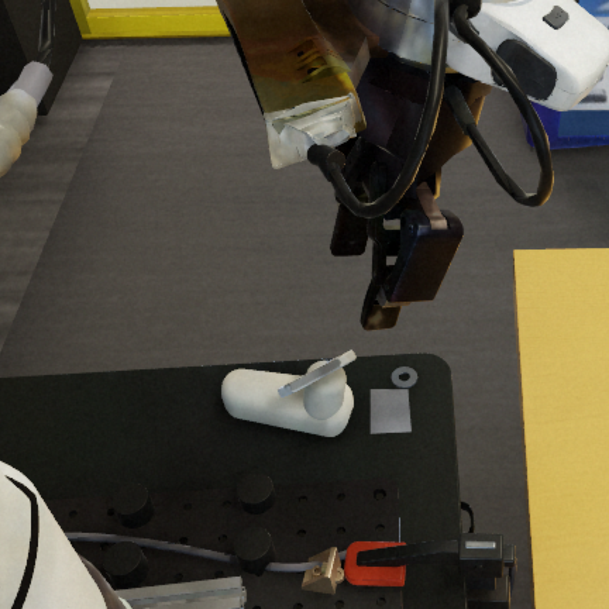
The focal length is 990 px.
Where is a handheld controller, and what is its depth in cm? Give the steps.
Position in the image: (241, 392)
Edge pixels: (228, 413), (350, 391)
Size in pixels = √((350 - 228)² + (413 - 391)²) = 124 px
Physical size ≈ 9.2 cm
Depth = focal length · physical size / size in pixels = 990 · 9.2 / 124 = 73.5 cm
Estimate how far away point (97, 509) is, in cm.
65.5
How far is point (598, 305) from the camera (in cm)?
82.6
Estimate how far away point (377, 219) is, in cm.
53.6
